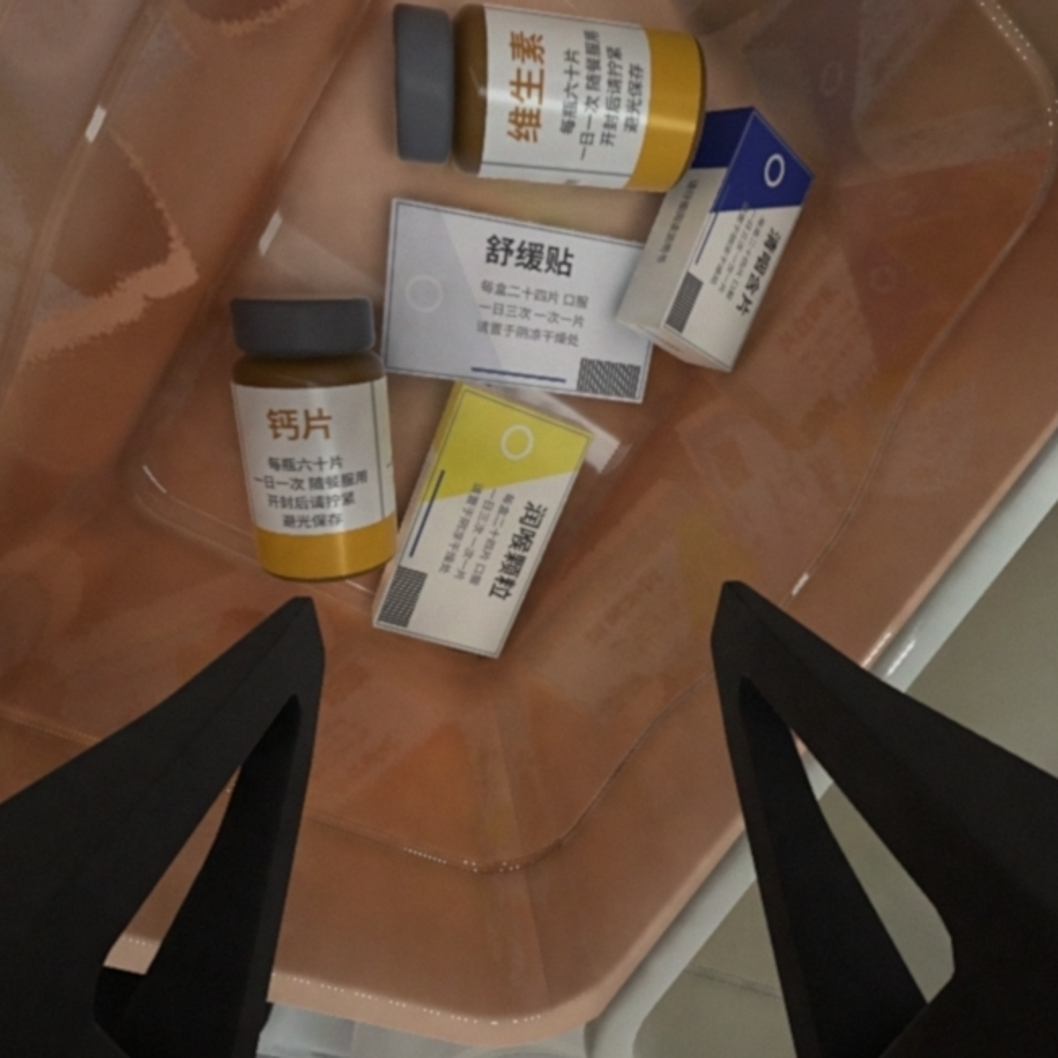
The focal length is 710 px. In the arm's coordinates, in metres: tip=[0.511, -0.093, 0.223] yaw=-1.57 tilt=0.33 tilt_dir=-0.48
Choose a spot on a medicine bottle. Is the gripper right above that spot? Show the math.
Medicine bottle: pixel (563, 77)
Where the gripper would land: (438, 396)
Error right in the image ≈ 0.041 m
Error up in the image ≈ 0.108 m
Image right, in the arm's axes = (cos(yaw), sin(yaw)) = (cos(-1.57), sin(-1.57)) = (0.001, -1.000)
Image up, in the arm's axes = (-sin(yaw), cos(yaw)) = (1.000, 0.001)
Move = error right × image right + error up × image up = 0.041 × (0.001, -1.000) + 0.108 × (1.000, 0.001) = (0.108, -0.041) m
New position = tip + move = (0.511, -0.093) + (0.108, -0.041) = (0.619, -0.134) m
Distance to move = √(0.108² + (-0.041)²) = 0.116 m
Lined up (within 0.02 m)? 0.116 ≥ 0.02, so no
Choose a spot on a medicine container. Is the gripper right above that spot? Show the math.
Medicine container: pixel (317, 433)
Where the gripper would land: (438, 396)
Error right in the image ≈ -0.044 m
Error up in the image ≈ -0.002 m
Image right, in the arm's axes = (cos(yaw), sin(yaw)) = (cos(-1.57), sin(-1.57)) = (0.001, -1.000)
Image up, in the arm's axes = (-sin(yaw), cos(yaw)) = (1.000, 0.001)
Move = error right × image right + error up × image up = -0.044 × (0.001, -1.000) + (-0.002) × (1.000, 0.001) = (-0.002, 0.044) m
New position = tip + move = (0.511, -0.093) + (-0.002, 0.044) = (0.509, -0.049) m
Distance to move = √((-0.002)² + 0.044²) = 0.044 m
Lined up (within 0.02 m)? 0.044 ≥ 0.02, so no
